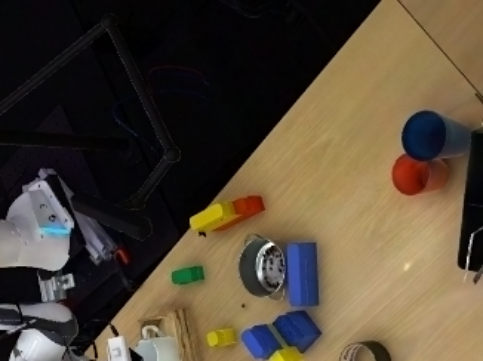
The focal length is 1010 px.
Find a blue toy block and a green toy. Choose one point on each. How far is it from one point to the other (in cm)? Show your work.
Blue toy block: pixel (261, 343), depth ≈ 193.1 cm
Green toy: pixel (185, 275), depth ≈ 221.0 cm
Gap across the image ≈ 18.7 cm
Depth gap = 221.0 - 193.1 = 27.9 cm
Distance = √(gap across the image² + depth gap²) = √(18.7² + 27.9²) = 33.6 cm
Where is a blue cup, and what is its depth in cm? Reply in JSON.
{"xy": [449, 138], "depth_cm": 167.0}
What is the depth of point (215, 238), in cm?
219.6
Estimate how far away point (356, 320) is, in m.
1.949
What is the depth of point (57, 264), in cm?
243.6
